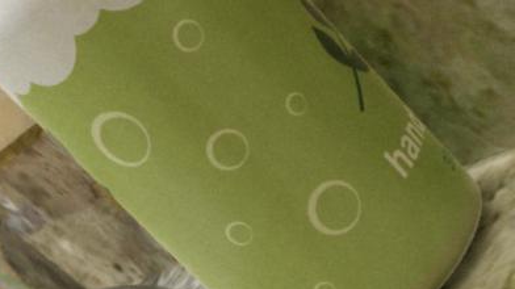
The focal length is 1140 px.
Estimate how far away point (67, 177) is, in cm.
45.8
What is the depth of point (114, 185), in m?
0.265
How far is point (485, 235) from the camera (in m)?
0.268
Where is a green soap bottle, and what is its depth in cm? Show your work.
Position in the image: (180, 95)
Edge pixels: (132, 216), (326, 18)
Size in the image = sqrt((326 - 132)^2 + (216 - 18)^2) = 277 px
Real size: about 6.4 cm
Distance from the camera = focal length * real size / size in the image = 1140 * 6.4 / 277 = 26.3 cm
